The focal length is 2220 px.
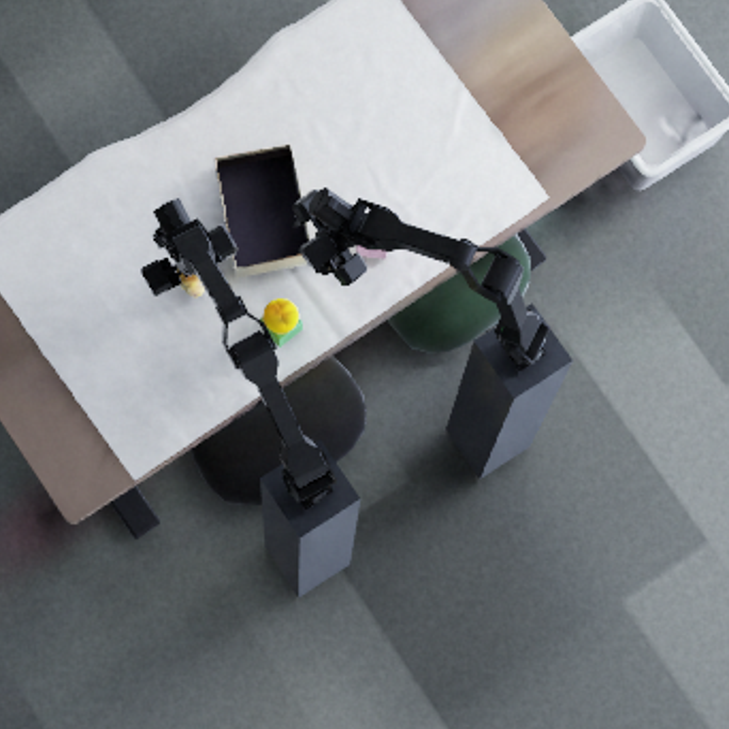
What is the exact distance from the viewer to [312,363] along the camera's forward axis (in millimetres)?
4408

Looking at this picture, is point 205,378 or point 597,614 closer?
point 205,378

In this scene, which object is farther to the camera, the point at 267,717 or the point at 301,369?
the point at 267,717

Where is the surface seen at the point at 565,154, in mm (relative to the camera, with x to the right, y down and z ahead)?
(411, -428, 4530)

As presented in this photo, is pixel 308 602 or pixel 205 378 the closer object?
pixel 205 378

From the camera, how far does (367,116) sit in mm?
4536

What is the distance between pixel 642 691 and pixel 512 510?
50.2 cm

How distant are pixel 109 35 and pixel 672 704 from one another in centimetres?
207.2

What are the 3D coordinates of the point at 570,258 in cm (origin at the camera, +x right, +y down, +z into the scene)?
(48.8, -25.0, 526.9)

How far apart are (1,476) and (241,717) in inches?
30.86

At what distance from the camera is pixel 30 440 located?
14.281 ft

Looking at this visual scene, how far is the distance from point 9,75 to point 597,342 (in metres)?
1.55

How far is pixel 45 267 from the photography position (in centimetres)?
443.7

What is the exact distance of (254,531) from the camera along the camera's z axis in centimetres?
508.8

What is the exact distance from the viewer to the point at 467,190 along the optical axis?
450.4 cm

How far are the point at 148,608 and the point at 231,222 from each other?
103.9 centimetres

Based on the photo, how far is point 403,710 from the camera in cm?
500.1

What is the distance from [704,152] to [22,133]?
5.375 feet

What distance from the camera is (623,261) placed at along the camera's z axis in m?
5.27

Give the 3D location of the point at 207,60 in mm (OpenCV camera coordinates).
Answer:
(-379, -736, 5361)

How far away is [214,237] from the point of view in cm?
430.9
